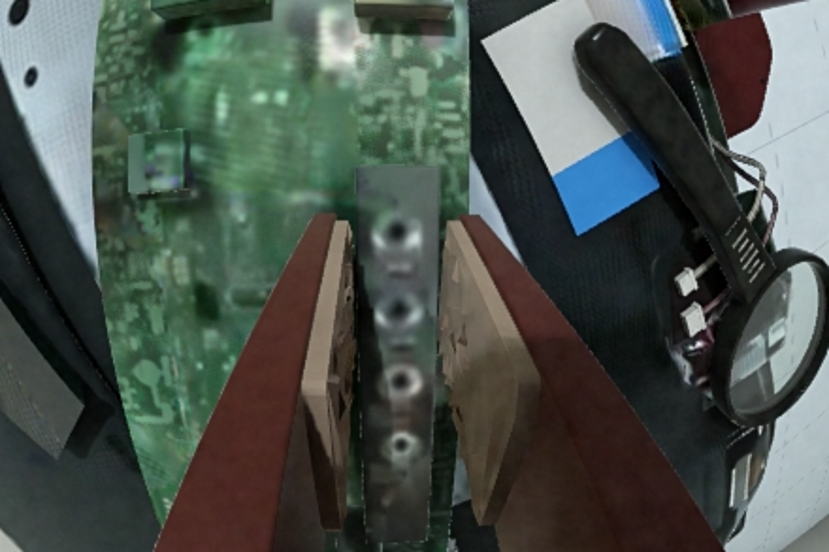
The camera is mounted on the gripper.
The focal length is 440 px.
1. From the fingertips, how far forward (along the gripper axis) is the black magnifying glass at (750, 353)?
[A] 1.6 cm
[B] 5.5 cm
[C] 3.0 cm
C
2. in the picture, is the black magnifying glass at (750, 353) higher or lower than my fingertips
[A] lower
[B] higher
A
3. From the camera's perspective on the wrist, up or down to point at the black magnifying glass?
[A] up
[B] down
B
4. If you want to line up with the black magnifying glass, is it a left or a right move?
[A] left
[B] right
B
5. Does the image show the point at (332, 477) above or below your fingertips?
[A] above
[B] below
B
